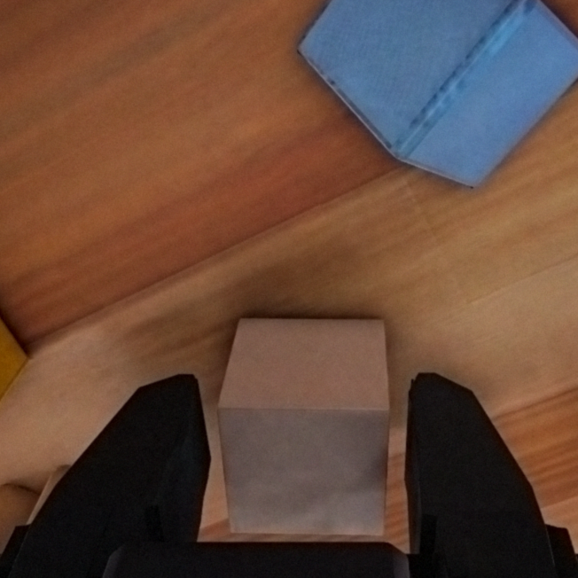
Depth of the wooden block at (308, 419) from the viewer? Answer: 124 millimetres.
distance from camera to the blue triangular block at (431, 32)? Answer: 107 millimetres.
Would you say the surface at (362, 319) lies more than 200 millimetres from where the camera is? Return a boolean. Answer: False
Tell me how far into the scene the surface at (523, 408) sits, measured from the camera. Answer: 156 millimetres.
Okay, the surface at (4, 200) versus the surface at (122, 566): which one's closer to the camera? Answer: The surface at (122, 566).
